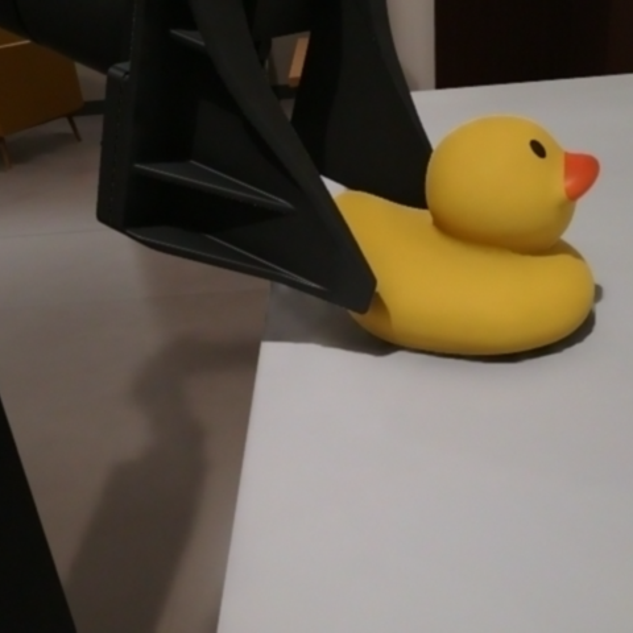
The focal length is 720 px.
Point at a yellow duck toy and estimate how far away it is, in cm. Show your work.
Position in the image: (488, 228)
Opposite edges: (466, 122), (466, 354)
Size in pixels = 354 - 122 = 232 px
True size ~ 7.1 cm
Depth = focal length * true size / size in pixels = 720 * 7.1 / 232 = 22.0 cm
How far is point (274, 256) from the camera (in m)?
0.221
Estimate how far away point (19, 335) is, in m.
2.025
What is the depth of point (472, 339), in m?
0.220
